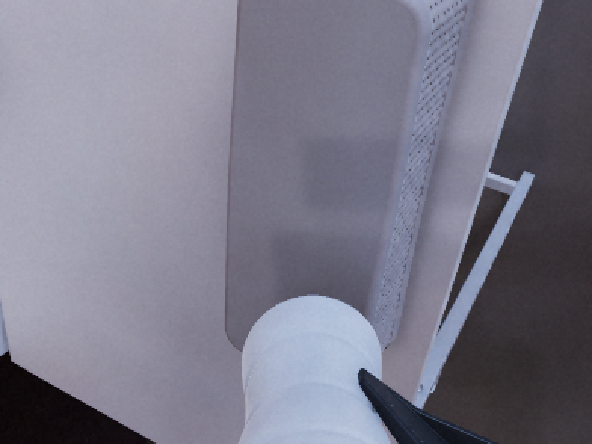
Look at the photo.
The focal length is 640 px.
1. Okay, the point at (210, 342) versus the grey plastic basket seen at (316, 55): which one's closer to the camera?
grey plastic basket seen at (316, 55)
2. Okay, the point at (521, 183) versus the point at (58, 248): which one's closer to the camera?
point at (58, 248)
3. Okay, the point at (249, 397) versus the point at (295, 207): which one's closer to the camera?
point at (249, 397)
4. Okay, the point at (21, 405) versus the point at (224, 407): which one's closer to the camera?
point at (224, 407)
